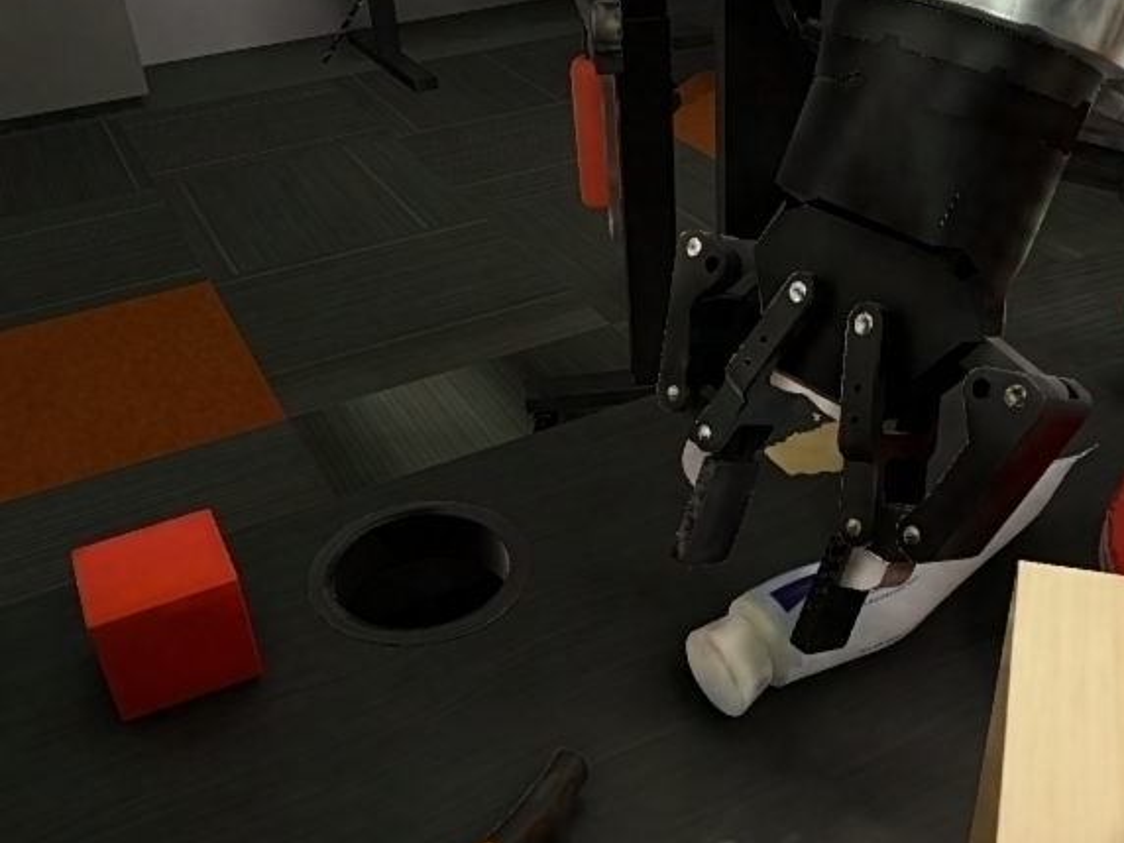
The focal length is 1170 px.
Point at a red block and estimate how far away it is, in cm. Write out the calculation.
Location: (177, 568)
Endpoints: (138, 530), (193, 697)
Size in the image = √((193 − 138)² + (697 − 530)²) = 176 px
True size ≈ 6.1 cm
Depth = focal length × true size / size in the image = 1170 × 6.1 / 176 = 40.6 cm
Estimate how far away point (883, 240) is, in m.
0.326
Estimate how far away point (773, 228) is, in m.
0.355
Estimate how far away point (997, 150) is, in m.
0.296
